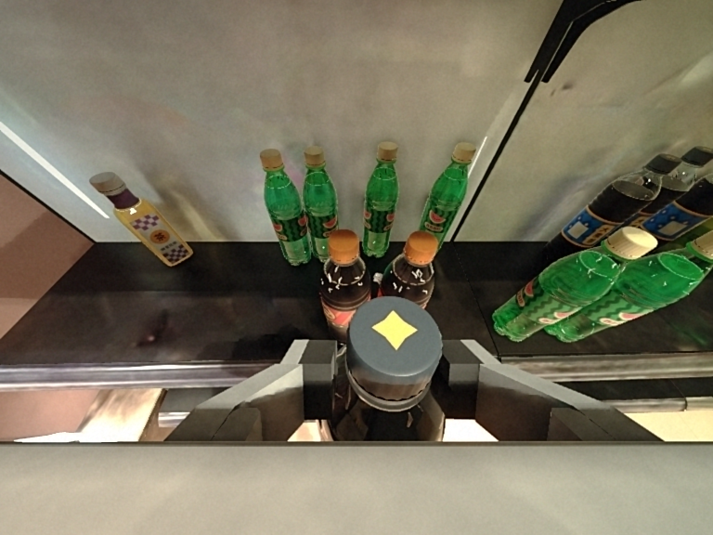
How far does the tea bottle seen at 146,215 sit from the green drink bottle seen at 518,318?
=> 65.8cm.
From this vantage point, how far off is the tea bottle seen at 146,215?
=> 38.6cm.
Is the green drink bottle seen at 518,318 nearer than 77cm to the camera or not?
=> Yes.
